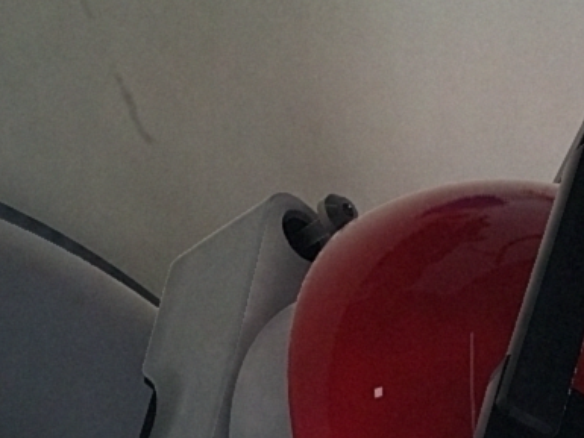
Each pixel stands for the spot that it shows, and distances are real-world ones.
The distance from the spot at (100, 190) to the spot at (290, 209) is 0.094 meters.
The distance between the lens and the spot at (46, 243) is 0.581 meters.
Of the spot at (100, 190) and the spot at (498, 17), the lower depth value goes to the spot at (100, 190).
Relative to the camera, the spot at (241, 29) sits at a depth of 0.669 meters.
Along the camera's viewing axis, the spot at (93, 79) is 0.631 meters out.
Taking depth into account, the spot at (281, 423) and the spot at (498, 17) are 0.256 meters apart.
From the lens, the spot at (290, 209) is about 0.529 meters away.
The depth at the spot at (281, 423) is 0.488 meters.
